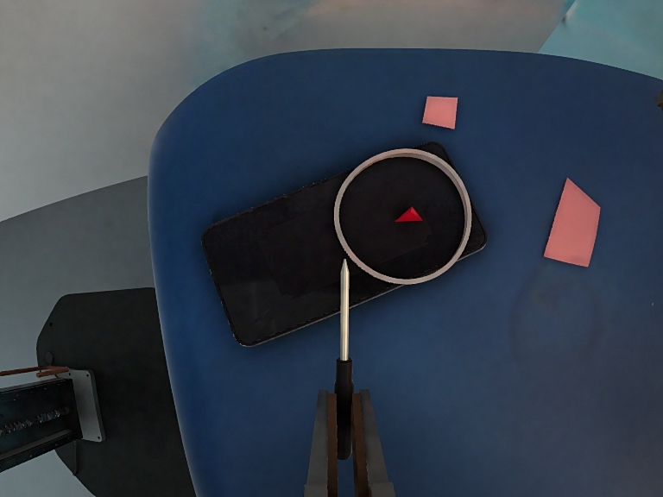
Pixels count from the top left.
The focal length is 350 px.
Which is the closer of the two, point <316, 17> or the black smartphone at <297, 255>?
Point <316, 17> and the black smartphone at <297, 255> differ in depth, and the closer of them is the black smartphone at <297, 255>.
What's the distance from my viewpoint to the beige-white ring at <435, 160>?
The camera sees the beige-white ring at <435, 160> at a depth of 0.201 m.
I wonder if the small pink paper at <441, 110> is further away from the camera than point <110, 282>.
No
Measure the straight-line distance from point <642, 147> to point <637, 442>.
A string stretched from point <642, 147> to point <637, 442> would measure 0.270 m.
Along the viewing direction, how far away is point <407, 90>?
Relative to the camera, point <407, 90> sits at a depth of 0.225 m.
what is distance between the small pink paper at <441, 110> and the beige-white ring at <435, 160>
As the crow flies, the small pink paper at <441, 110> to the beige-white ring at <435, 160> is 0.047 m.
